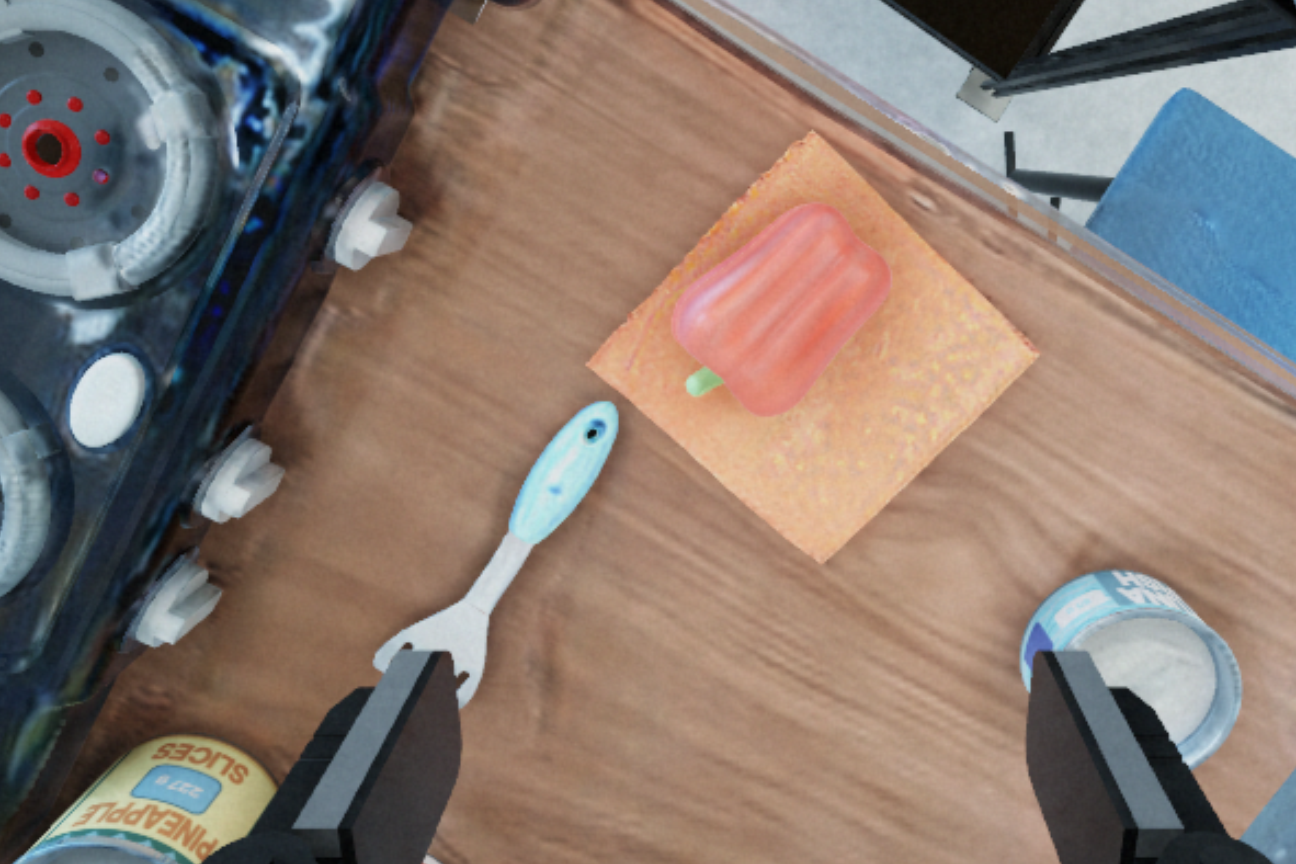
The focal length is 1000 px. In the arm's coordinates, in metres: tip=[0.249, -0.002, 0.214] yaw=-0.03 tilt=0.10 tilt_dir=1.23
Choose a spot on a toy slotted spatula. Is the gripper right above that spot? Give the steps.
Toy slotted spatula: at (452, 628)
Going straight down, the gripper lands at: (735, 389)
Offset right in the picture: about -0.097 m
Offset up in the picture: about -0.080 m
Picture right, in the arm's axes = (cos(yaw), sin(yaw)) = (cos(-0.03), sin(-0.03)) = (1.000, -0.030)
Picture up, in the arm's axes = (-sin(yaw), cos(yaw)) = (0.030, 1.000)
Move = offset right * picture right + offset up * picture up = -0.097 * (1.000, -0.030) + (-0.080) * (0.030, 1.000) = (-0.099, -0.077) m
Goal = tip + move = (0.249, -0.002) + (-0.099, -0.077) = (0.150, -0.079) m
Length of the move = sqrt((-0.099)^2 + (-0.077)^2) = 0.125 m
Lined up (within 0.02 m)? 0.125 >= 0.02, so no
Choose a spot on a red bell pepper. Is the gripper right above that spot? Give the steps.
Red bell pepper: at (797, 314)
Going straight down, the gripper lands at: (735, 389)
Offset right in the picture: about 0.018 m
Offset up in the picture: about 0.033 m
Picture right, in the arm's axes = (cos(yaw), sin(yaw)) = (cos(-0.03), sin(-0.03)) = (1.000, -0.030)
Picture up, in the arm's axes = (-sin(yaw), cos(yaw)) = (0.030, 1.000)
Move = offset right * picture right + offset up * picture up = 0.018 * (1.000, -0.030) + 0.033 * (0.030, 1.000) = (0.019, 0.032) m
Goal = tip + move = (0.249, -0.002) + (0.019, 0.032) = (0.268, 0.030) m
Length of the move = sqrt(0.019^2 + 0.032^2) = 0.037 m
Lined up (within 0.02 m)? 0.037 >= 0.02, so no
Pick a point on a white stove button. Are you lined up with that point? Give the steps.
White stove button: at (95, 404)
Going straight down, the gripper lands at: (735, 389)
Offset right in the picture: about -0.184 m
Offset up in the picture: about 0.008 m
Picture right, in the arm's axes = (cos(yaw), sin(yaw)) = (cos(-0.03), sin(-0.03)) = (1.000, -0.030)
Picture up, in the arm's axes = (-sin(yaw), cos(yaw)) = (0.030, 1.000)
Move = offset right * picture right + offset up * picture up = -0.184 * (1.000, -0.030) + 0.008 * (0.030, 1.000) = (-0.184, 0.014) m
Goal = tip + move = (0.249, -0.002) + (-0.184, 0.014) = (0.065, 0.012) m
Length of the move = sqrt((-0.184)^2 + 0.014^2) = 0.185 m
Lined up (within 0.02 m)? 0.185 >= 0.02, so no
